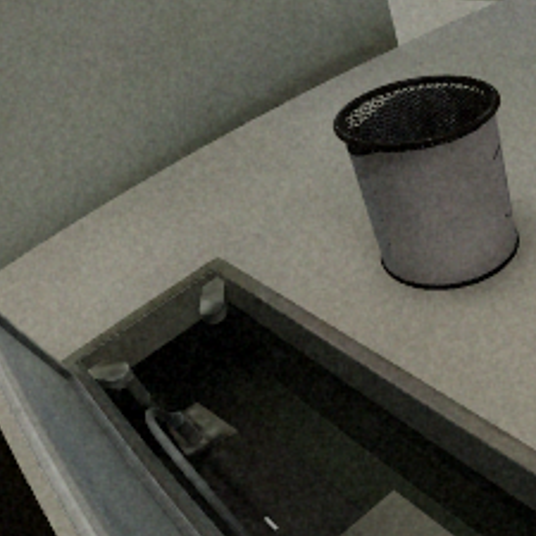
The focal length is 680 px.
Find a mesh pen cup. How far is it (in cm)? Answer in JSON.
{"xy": [401, 175], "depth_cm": 34.0}
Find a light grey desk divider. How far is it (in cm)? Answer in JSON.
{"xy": [113, 72], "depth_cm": 56.4}
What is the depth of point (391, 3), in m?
1.026
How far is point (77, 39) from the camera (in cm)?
53.0
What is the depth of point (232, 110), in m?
0.655
